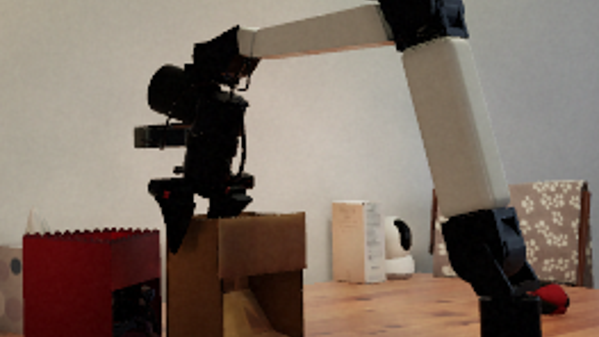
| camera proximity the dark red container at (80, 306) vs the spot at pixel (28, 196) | the dark red container at (80, 306) |
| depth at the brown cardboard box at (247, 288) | 1.58 m |
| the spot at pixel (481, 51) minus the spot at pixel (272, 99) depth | 0.40 m |
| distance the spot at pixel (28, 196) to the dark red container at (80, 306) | 0.43 m |
